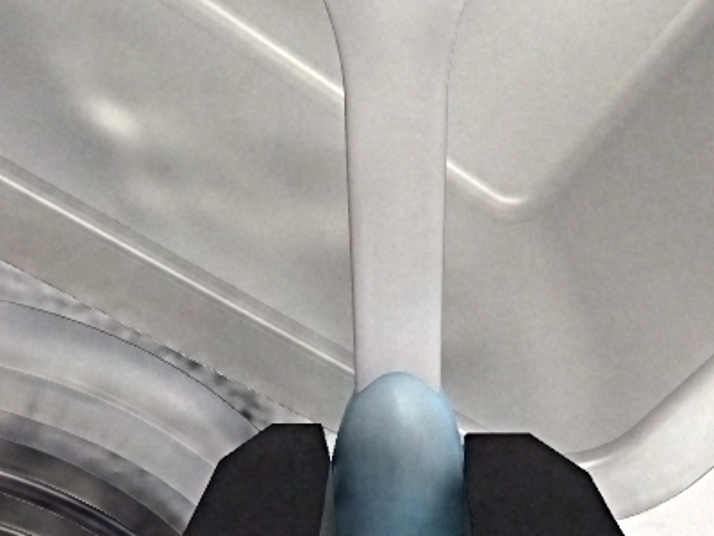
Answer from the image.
Operator: Camera distance of the spot at pixel 363,242? (Unit: cm) Use a full sentence.
Robot: The spot at pixel 363,242 appears at a camera distance of 8 cm.
Operator: Depth reading at the spot at pixel 240,508? (Unit: cm) Use a full sentence.
Robot: The depth at the spot at pixel 240,508 is 9 cm.
Operator: I'm wondering how far the spot at pixel 398,222 is from the spot at pixel 215,497. (Unit: cm) Use a full sentence.
Robot: Measured in 3D, the distance from the spot at pixel 215,497 to the spot at pixel 398,222 is 3 cm.
Operator: please estimate depth for the spot at pixel 484,483
(Unit: cm) Use a full sentence.
Robot: The estimated depth of the spot at pixel 484,483 from the camera is 9 cm.
Operator: I want to know how far the spot at pixel 165,352 is from the spot at pixel 240,508. (Unit: cm) Use a full sentence.
Robot: The distance separating the spot at pixel 165,352 and the spot at pixel 240,508 is roughly 6 cm.
Operator: Can you tell how far the spot at pixel 398,222 is from the camera? (Unit: cm) Use a full sentence.
Robot: Looking through the camera, the spot at pixel 398,222 is about 8 cm away.
Operator: The spot at pixel 215,497 is how far from the camera? (Unit: cm) Use a full sentence.
Robot: From the viewpoint of this photo, the spot at pixel 215,497 is 9 cm away.
